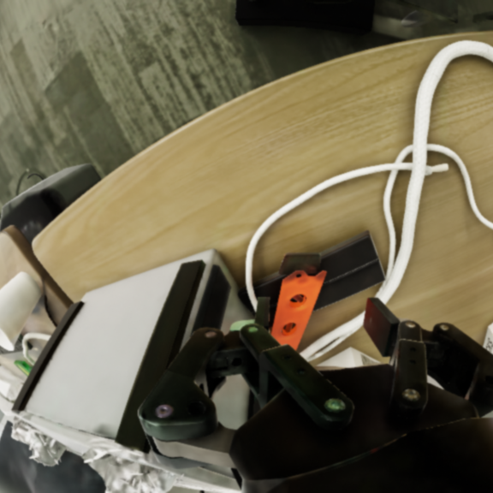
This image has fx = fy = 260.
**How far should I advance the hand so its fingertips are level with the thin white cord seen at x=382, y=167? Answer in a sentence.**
The axial distance from the jaws to the thin white cord seen at x=382, y=167 is 60 millimeters.

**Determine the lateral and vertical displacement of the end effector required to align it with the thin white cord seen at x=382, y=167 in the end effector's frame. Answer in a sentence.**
The sideways and vertical offset from the gripper's axis to the thin white cord seen at x=382, y=167 is 64 millimeters to the right and 97 millimeters up.

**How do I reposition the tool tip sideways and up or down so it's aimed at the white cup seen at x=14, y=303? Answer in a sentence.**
Aiming the tool tip at the white cup seen at x=14, y=303 without moving forward requires 406 millimeters to the left and 65 millimeters down.

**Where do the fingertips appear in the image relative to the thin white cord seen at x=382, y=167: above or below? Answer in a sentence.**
In the image, the fingertips are below the thin white cord seen at x=382, y=167.

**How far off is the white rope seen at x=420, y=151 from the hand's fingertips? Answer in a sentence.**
Measured at the fingertips, my distance to the white rope seen at x=420, y=151 is 152 millimeters.

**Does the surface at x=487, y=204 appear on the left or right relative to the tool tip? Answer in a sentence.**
To bring the tool in line with the surface at x=487, y=204, nudge it right.

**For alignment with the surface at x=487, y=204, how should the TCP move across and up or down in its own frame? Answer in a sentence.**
In the end effector's frame, pointing the fingers straight at the surface at x=487, y=204 calls for a shift of 219 millimeters to the right and 74 millimeters up.

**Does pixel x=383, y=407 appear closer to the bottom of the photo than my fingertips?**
Yes.

